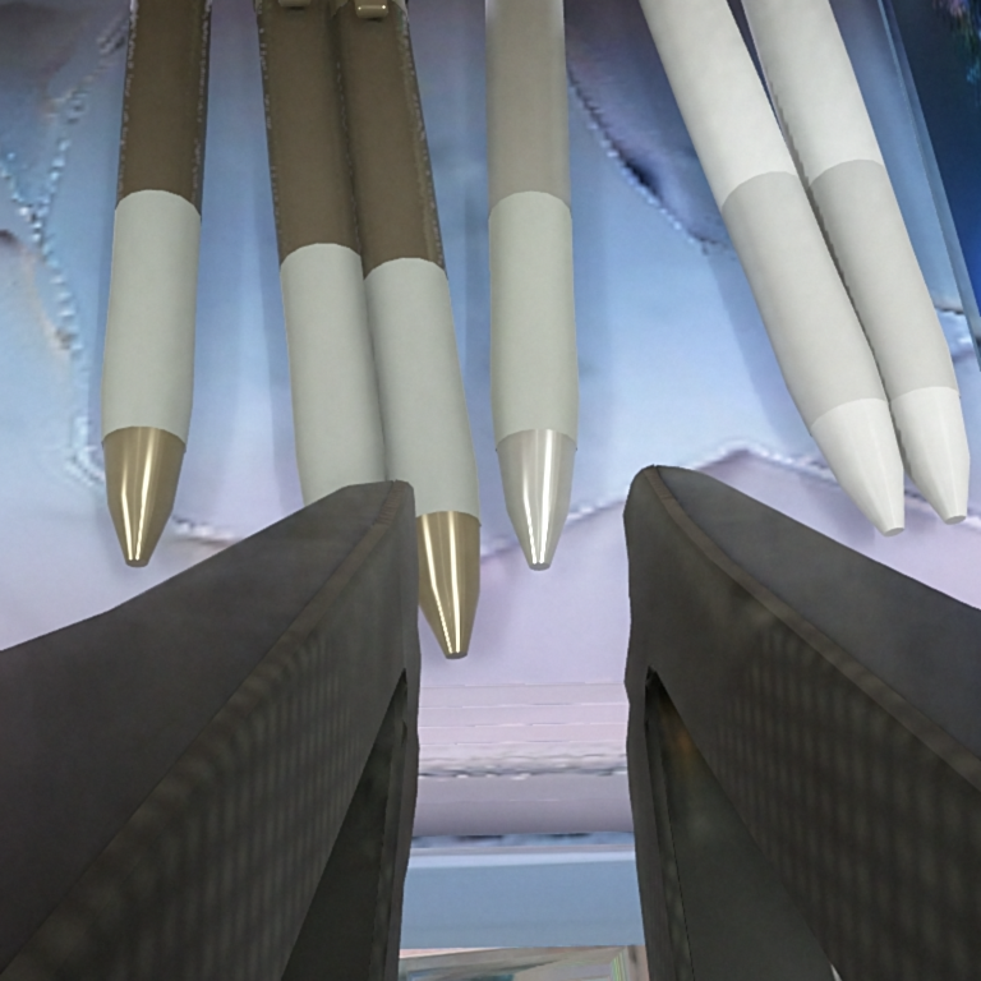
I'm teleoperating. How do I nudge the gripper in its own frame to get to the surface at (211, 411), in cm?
Using the gripper's own axes, the move from the fingertips to the surface at (211, 411) is 3.7 cm to the left, 1.8 cm down and 5.7 cm forward.

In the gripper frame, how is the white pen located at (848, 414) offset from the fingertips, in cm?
In the end effector's own frame, reaching the white pen located at (848, 414) takes a move of 3.9 cm to the right, 1.4 cm down and 4.8 cm forward.

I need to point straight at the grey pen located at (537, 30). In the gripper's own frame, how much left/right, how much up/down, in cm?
Move 0.4 cm to the right and 2.0 cm up.

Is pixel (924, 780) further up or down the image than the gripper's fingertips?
In the image, pixel (924, 780) appears further down.

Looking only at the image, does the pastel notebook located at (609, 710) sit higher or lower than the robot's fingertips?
The pastel notebook located at (609, 710) is lower in the image.

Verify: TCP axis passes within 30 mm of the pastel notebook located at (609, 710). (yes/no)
no

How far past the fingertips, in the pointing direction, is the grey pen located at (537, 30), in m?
I'd say 0.101 m.

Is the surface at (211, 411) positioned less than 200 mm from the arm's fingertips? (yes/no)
yes

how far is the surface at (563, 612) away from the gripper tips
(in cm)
4.7 cm away.

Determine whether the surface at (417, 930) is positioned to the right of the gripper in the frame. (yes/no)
no

